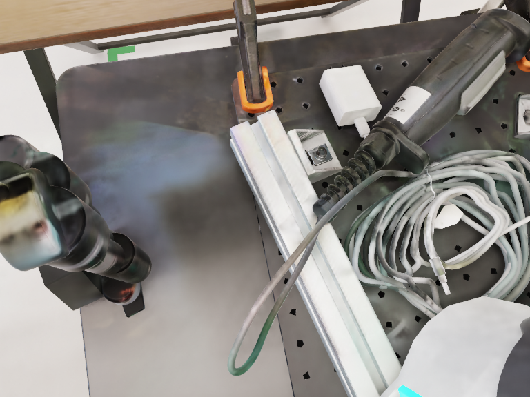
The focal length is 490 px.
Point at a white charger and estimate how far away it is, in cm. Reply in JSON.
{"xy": [353, 92], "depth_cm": 42.2}
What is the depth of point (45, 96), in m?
0.864
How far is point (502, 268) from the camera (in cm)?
42.5
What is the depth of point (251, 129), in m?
0.398
